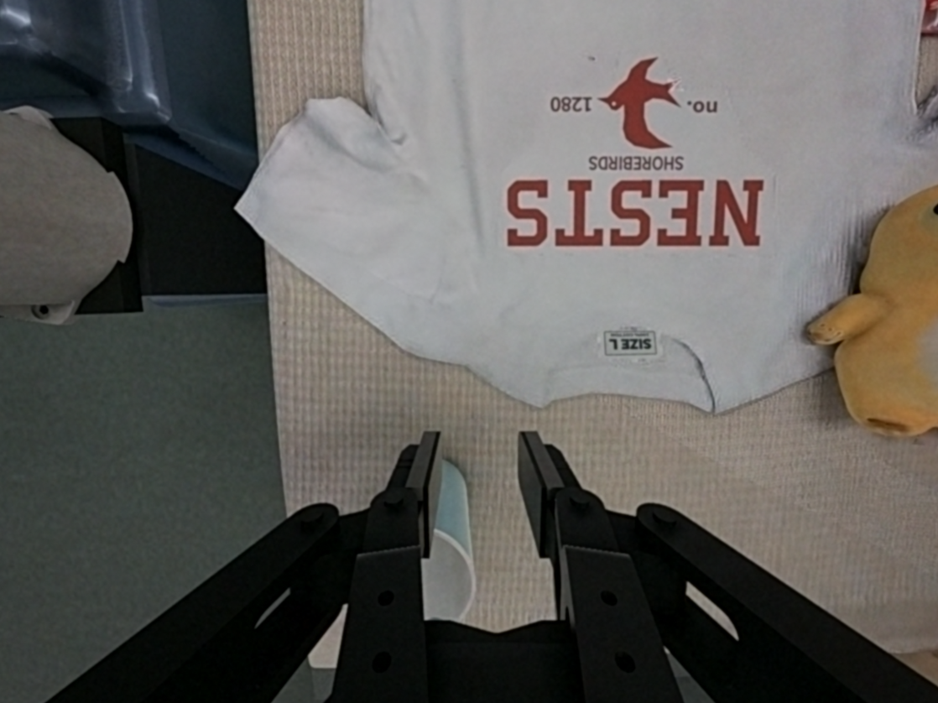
1. Do we move right or left to line up with the spot at pixel (x=415, y=329)?
Left.
2. Do we move right or left to line up with the spot at pixel (x=39, y=226)?
Left.
3. How far does the hand have to reach forward to get level with the spot at pixel (x=415, y=329)?
18.7 cm.
4. i need the depth for the spot at pixel (x=39, y=226)
23.7 cm.
5. Up or down, going by the wrist camera, to point the end effector at the spot at pixel (x=39, y=226)?
Up.
